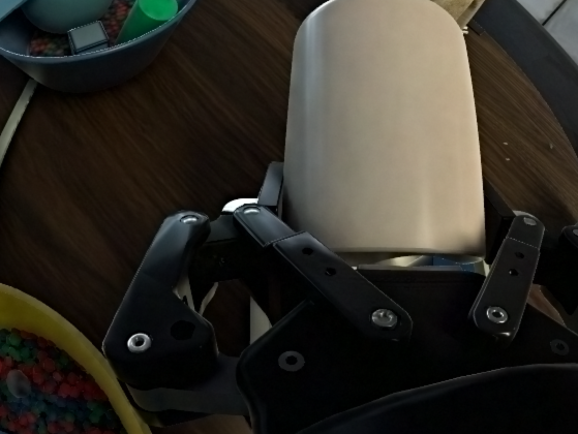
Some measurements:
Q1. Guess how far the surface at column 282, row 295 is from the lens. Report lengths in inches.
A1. Around 4.0 inches.

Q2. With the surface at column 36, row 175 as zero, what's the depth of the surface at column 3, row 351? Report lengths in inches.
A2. Around -2.9 inches.

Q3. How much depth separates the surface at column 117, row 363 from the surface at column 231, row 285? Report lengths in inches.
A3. Around 6.4 inches.

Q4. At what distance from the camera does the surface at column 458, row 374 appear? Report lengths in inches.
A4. Around 2.7 inches.

